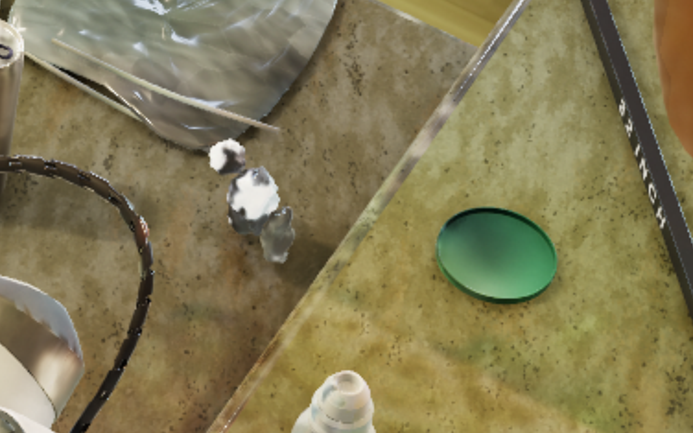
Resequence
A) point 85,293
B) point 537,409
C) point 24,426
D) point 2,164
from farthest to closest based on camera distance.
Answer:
point 85,293 → point 537,409 → point 2,164 → point 24,426

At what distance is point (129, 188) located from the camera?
2695 millimetres

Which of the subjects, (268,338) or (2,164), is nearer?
(2,164)

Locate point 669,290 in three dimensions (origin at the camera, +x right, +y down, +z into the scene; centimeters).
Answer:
(22.7, 5.2, 249.4)

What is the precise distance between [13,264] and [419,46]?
415 mm

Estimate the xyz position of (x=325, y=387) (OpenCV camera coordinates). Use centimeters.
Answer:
(-1.3, 10.2, 211.9)

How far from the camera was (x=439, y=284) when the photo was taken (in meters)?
2.461

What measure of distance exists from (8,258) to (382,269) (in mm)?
323

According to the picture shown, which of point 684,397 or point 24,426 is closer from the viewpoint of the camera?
point 24,426

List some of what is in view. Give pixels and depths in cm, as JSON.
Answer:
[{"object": "plastic bag", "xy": [214, 41], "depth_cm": 279.4}, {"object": "crumpled foil", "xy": [247, 194], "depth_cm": 263.2}, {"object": "green lid", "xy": [494, 273], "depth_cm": 247.3}]

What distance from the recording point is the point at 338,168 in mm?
2746

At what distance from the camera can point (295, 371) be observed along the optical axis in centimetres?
238.6

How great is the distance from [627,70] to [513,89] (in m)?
0.086

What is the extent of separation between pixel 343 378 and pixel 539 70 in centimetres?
55.6

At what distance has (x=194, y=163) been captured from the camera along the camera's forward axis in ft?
8.937

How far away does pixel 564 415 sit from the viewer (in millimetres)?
2400

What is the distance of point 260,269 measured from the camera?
2.664 metres

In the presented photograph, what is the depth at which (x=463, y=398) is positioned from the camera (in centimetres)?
239.4
